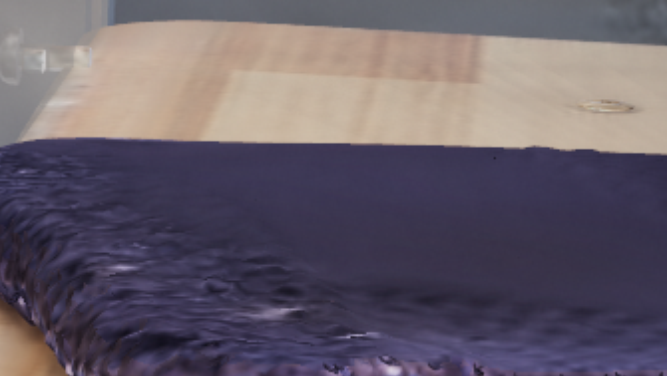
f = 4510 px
Between point <431, 112> and the purple cloth at pixel <220, 259>, the one that lies farther from the camera is point <431, 112>.
The real-world distance between point <478, 267> and the purple cloth at pixel <220, 259> is approximately 0.02 m.
Between point <592, 58> and point <468, 124>, the distance is 0.06 m.
Of point <18, 349> and point <468, 124>, the more remote from the camera is point <468, 124>.
Point <239, 255> lies at a distance from point <431, 112> of about 0.15 m.
In this photo, of point <592, 58> and point <478, 267>, the more distant one is point <592, 58>.
From point <216, 371> to point <18, 349> it is 0.05 m.
